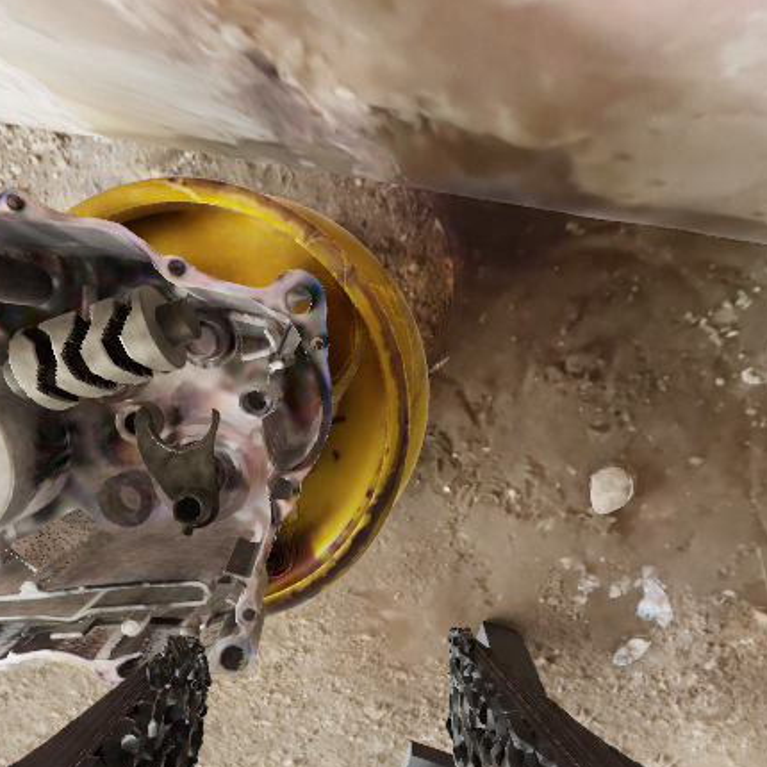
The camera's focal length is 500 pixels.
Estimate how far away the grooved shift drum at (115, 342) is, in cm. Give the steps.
True size ≈ 8.4 cm
Edge pixels: (5, 381), (196, 315)
Size in pixels = sqrt((196 - 5)^2 + (381 - 315)^2) = 202 px
Depth = focal length * true size / size in pixels = 500 * 8.4 / 202 = 20.8 cm
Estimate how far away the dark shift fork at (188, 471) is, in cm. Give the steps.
True size ≈ 3.2 cm
Edge pixels: (148, 471), (217, 472)
Size in pixels = sqrt((217 - 148)^2 + (472 - 471)^2) = 69 px
Depth = focal length * true size / size in pixels = 500 * 3.2 / 69 = 23.2 cm
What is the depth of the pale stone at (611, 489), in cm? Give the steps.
True size ≈ 4.2 cm
Edge pixels: (611, 467), (611, 511)
Size in pixels = 511 - 467 = 44 px
Depth = focal length * true size / size in pixels = 500 * 4.2 / 44 = 47.7 cm
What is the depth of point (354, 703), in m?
0.561
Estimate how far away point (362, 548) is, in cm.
27.0
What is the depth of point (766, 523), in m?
0.483
